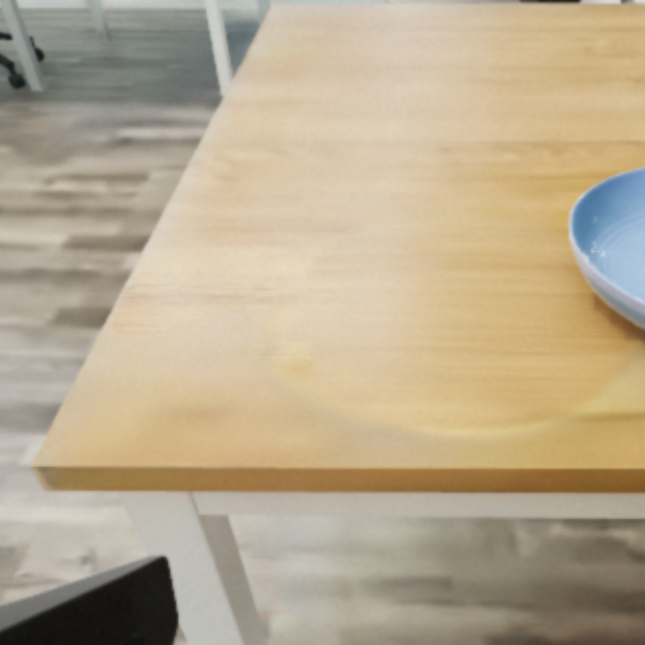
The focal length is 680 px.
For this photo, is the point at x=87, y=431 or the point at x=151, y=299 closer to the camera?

The point at x=87, y=431.

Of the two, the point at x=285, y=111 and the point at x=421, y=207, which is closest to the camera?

The point at x=421, y=207.

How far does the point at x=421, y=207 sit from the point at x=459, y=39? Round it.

50 centimeters.

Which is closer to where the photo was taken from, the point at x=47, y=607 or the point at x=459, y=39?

The point at x=47, y=607.

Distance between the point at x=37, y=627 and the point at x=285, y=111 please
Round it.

82 centimeters.

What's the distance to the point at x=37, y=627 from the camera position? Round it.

7 centimeters.

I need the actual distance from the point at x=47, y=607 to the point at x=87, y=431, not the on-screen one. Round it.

37 centimeters.

